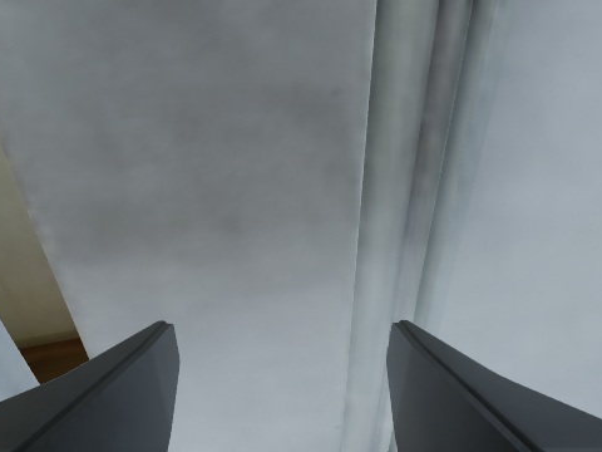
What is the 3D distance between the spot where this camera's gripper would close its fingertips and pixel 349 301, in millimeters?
62

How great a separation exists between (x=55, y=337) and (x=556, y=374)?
127.8 cm

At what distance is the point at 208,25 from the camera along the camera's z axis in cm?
11.6

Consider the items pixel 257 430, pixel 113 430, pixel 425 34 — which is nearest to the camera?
pixel 113 430

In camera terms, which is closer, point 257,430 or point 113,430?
point 113,430

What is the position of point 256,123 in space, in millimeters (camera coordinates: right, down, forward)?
(-8, -19, 133)

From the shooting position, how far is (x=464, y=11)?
0.135 meters

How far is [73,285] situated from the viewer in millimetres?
156

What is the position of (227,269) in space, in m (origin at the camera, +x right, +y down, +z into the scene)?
(-0.017, 0.010, 0.162)

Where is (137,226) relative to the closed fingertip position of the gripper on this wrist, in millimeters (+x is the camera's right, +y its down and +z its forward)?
(-31, -19, 25)

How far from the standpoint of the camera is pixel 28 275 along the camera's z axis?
123.1 centimetres

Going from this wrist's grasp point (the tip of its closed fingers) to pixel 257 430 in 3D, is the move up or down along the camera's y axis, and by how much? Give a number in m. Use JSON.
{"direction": "down", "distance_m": 0.044}

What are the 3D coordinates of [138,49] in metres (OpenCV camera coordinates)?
(-0.027, -0.029, 0.117)

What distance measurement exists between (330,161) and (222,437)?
0.114 meters

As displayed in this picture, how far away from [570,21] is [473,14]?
0.017 metres

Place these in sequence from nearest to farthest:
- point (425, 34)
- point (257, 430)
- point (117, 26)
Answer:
point (117, 26), point (425, 34), point (257, 430)

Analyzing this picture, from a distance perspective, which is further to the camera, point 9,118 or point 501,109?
point 501,109

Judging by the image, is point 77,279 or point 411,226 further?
point 411,226

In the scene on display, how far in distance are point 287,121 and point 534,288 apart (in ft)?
0.317

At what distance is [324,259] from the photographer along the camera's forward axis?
0.166 m

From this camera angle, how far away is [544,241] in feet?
0.588

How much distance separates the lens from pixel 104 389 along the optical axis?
0.077 meters

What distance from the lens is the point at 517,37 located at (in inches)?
5.18

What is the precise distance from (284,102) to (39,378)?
1.352 metres

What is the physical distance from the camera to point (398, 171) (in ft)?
0.538

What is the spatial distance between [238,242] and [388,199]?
0.126 feet

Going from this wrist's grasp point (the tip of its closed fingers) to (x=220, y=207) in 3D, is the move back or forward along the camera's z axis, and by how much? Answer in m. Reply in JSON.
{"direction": "forward", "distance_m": 0.026}
